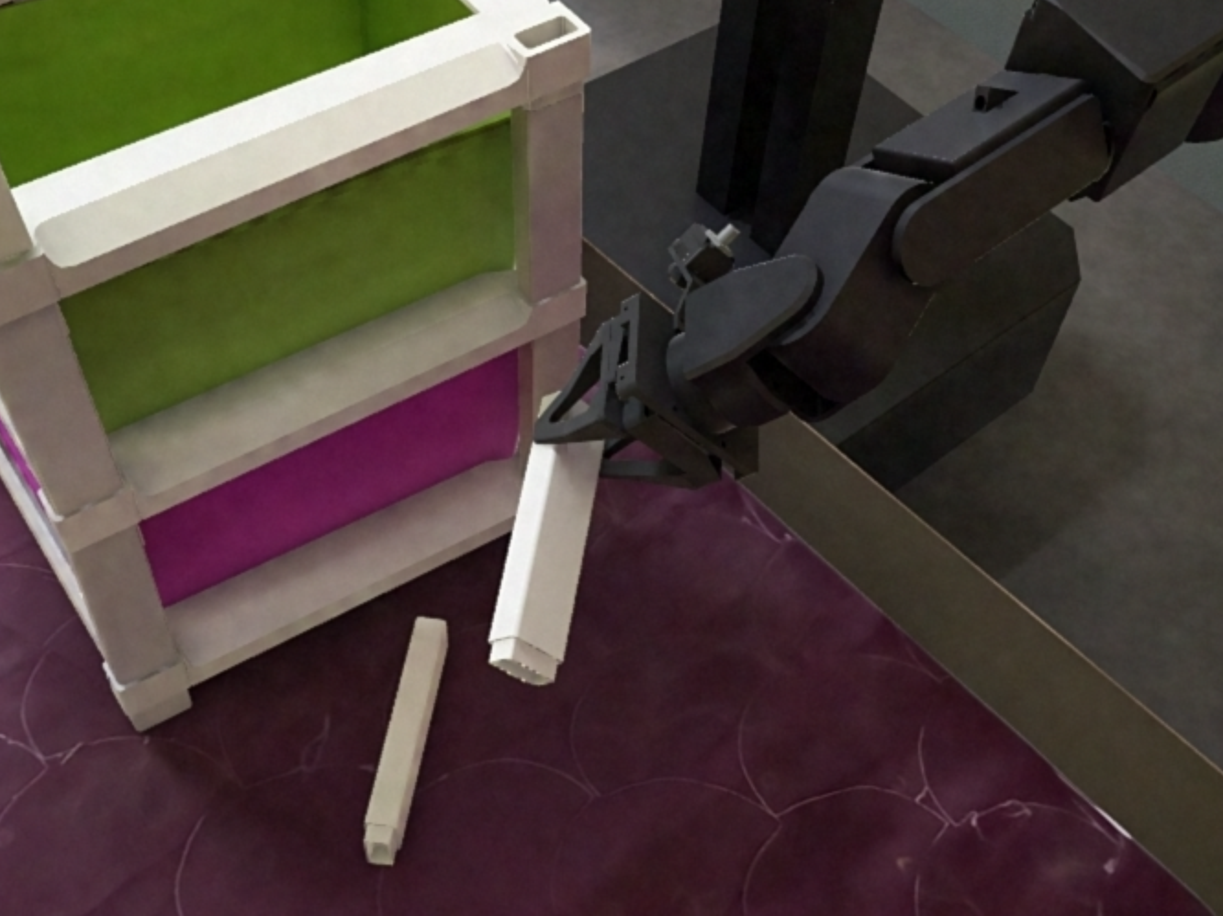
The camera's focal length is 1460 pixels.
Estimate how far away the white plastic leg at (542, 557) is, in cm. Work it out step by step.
Physical span ≈ 4.0 cm
Endpoints: (508, 551), (580, 565)
Span in the image = √((580 - 508)² + (565 - 551)²) = 73 px
Distance from the camera = focal length · physical span / span in the image = 1460 · 4.0 / 73 = 80.0 cm
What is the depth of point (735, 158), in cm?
164.8
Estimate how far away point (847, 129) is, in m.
1.586
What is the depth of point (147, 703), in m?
0.931
